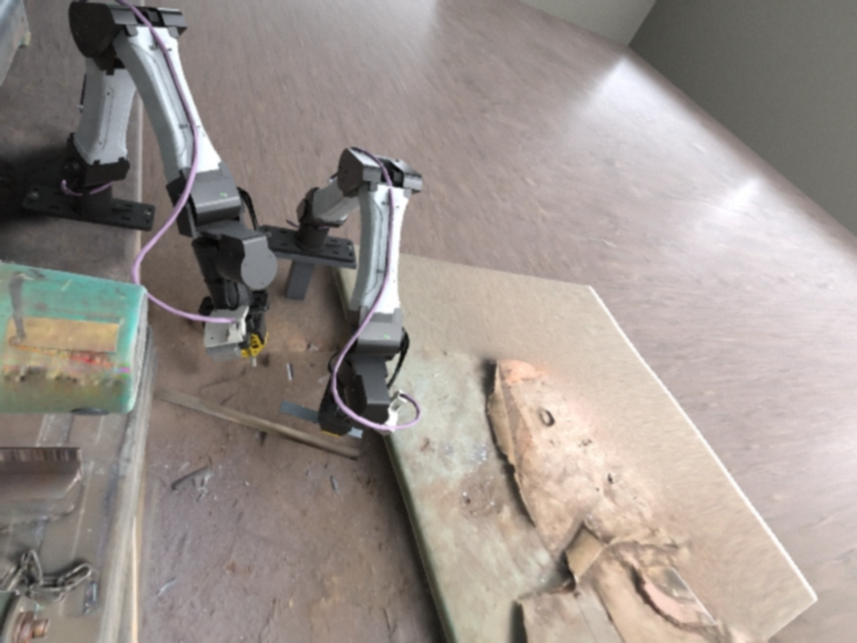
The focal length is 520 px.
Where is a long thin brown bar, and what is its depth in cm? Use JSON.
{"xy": [323, 445], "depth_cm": 97.7}
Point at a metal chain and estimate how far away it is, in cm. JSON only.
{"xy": [39, 582], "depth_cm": 50.7}
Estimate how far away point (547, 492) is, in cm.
104.3
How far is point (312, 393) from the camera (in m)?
1.053
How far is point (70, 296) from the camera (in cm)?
41.2
